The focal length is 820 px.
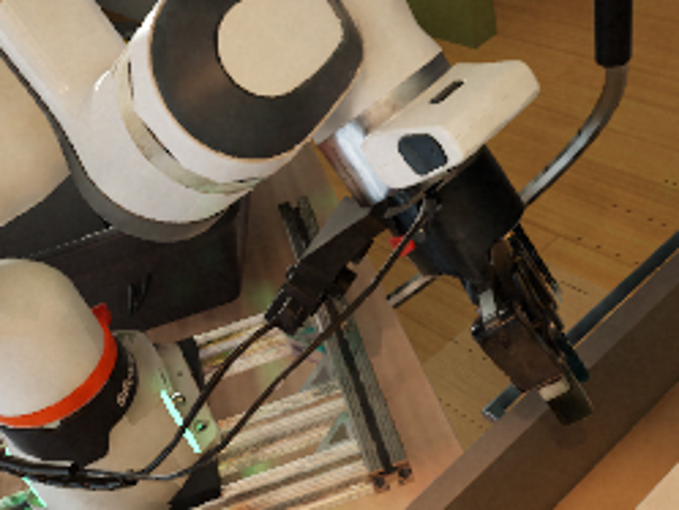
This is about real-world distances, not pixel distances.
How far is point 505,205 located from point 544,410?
21.4cm

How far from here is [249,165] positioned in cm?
39.9

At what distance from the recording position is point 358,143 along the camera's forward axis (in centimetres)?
45.3

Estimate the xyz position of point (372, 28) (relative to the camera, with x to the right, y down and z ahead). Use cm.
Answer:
(1.7, -11.5, 44.2)

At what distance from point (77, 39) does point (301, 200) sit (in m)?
0.546

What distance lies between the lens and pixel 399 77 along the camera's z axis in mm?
445

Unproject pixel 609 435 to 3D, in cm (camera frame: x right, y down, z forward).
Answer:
(24.1, 16.2, 71.2)

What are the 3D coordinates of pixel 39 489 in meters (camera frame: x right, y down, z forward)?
(-0.264, 0.207, 0.698)

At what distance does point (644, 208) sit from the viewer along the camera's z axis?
202.7 cm

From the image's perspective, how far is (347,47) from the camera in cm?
41.1

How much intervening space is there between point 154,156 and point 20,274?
0.814 feet

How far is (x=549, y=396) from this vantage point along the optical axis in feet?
1.589

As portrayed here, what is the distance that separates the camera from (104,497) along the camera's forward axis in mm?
672

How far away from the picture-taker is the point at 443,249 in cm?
46.9

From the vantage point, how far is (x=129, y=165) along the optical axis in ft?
1.416
